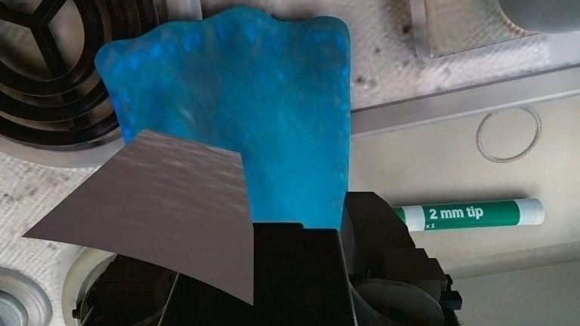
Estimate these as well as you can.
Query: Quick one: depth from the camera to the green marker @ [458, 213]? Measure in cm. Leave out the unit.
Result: 25.3
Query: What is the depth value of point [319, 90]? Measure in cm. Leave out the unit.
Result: 16.2
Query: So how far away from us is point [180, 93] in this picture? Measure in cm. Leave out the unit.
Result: 15.5
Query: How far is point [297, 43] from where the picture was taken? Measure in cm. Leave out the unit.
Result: 15.7
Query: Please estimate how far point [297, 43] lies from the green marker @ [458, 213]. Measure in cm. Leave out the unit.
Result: 16.8
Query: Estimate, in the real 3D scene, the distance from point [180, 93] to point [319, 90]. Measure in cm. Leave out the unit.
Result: 5.8
